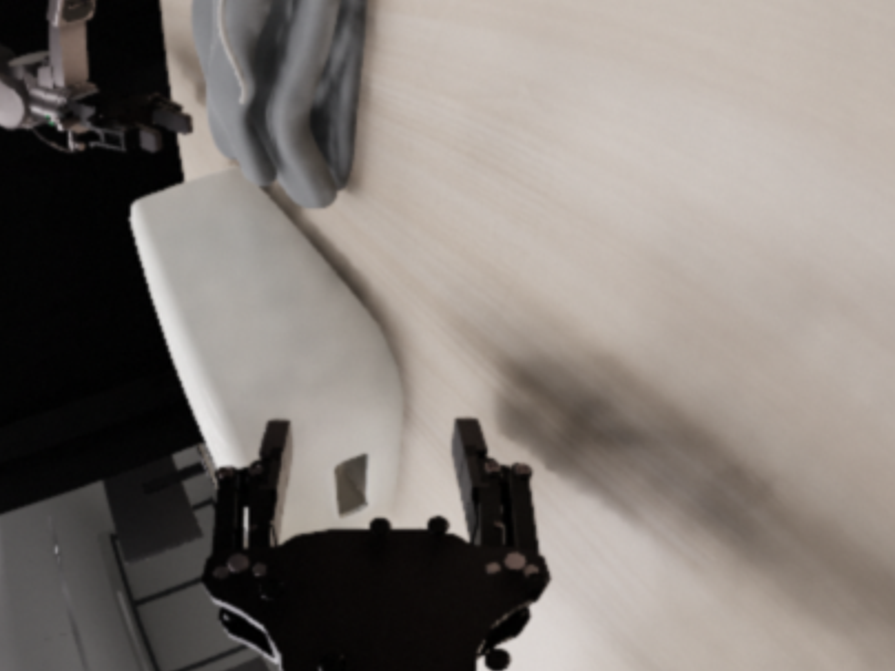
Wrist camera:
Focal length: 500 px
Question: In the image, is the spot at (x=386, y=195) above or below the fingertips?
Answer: The spot at (x=386, y=195) appears above the fingertips in the image.

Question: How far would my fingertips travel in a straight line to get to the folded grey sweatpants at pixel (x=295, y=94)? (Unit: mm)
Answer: Close to 132 millimetres.

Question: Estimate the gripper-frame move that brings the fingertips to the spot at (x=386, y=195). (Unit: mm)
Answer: It's 7 millimetres to the right, 73 millimetres up and 62 millimetres forward in the gripper's frame.

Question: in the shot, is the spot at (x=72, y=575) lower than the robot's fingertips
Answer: Yep.

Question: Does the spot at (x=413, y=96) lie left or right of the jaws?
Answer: That's right.

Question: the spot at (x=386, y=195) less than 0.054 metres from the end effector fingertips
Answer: nope

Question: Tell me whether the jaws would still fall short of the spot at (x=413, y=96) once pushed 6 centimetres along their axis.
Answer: nope

